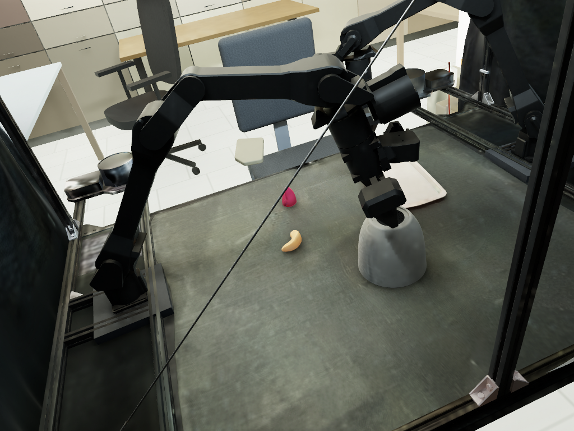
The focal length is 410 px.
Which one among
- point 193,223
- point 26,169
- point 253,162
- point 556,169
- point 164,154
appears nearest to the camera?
point 556,169

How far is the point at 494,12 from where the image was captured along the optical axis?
2.575ft

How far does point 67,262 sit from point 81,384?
33.6cm

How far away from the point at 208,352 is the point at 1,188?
22.16 inches

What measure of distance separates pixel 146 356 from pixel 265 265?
0.896ft

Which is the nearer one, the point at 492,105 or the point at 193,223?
the point at 193,223

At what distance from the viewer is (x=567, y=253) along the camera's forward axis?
72.7cm

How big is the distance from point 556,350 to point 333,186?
0.579 meters

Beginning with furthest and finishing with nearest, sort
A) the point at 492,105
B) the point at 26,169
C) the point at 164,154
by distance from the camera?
1. the point at 492,105
2. the point at 26,169
3. the point at 164,154

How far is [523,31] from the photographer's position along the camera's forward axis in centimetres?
109.1

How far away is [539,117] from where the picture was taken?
2.857 ft

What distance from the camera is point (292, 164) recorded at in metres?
1.815

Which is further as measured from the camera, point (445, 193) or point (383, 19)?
point (445, 193)

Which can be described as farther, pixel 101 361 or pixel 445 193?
pixel 445 193

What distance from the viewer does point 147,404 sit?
625mm

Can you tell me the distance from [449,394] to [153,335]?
47.5 centimetres

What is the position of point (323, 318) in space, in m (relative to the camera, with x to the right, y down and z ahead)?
(0.062, 0.175, 0.701)

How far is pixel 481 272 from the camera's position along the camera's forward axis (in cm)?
72.5

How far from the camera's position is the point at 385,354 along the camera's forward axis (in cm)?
62.6

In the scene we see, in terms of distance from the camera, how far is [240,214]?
3.269ft

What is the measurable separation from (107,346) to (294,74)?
56.3 cm

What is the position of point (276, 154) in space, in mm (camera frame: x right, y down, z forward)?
(-48, -286, 1924)

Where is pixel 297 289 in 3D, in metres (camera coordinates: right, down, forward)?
(0.019, 0.137, 0.765)
